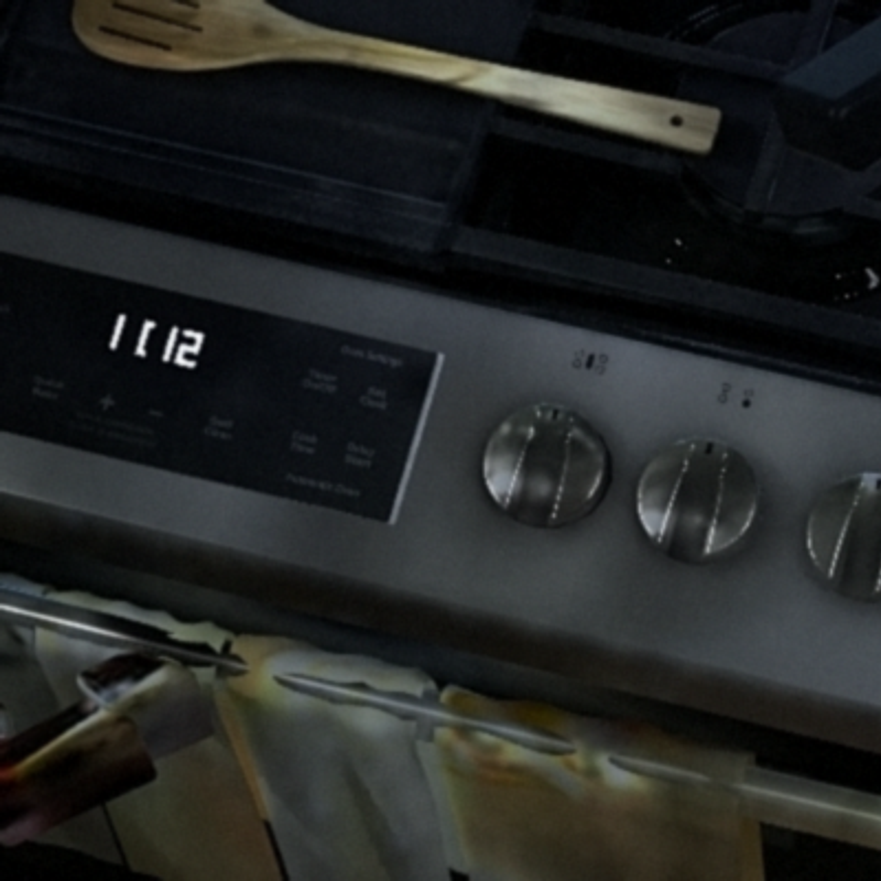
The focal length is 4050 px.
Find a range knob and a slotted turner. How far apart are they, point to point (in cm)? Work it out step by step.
Range knob: at (710, 485), depth ~ 172.7 cm
Slotted turner: at (223, 20), depth ~ 183.6 cm
Difference in the image plane ~ 30.4 cm
Depth difference = 183.6 - 172.7 = 10.9 cm
Total distance = sqrt(difference in the image plane**2 + depth difference**2) = sqrt(30.4**2 + 10.9**2) = 32.3 cm
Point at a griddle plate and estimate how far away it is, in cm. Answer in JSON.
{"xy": [311, 142], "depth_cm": 181.3}
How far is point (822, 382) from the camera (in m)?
1.76
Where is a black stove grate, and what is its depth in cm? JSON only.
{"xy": [844, 331], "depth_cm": 174.4}
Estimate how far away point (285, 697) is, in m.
1.86
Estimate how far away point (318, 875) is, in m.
2.04
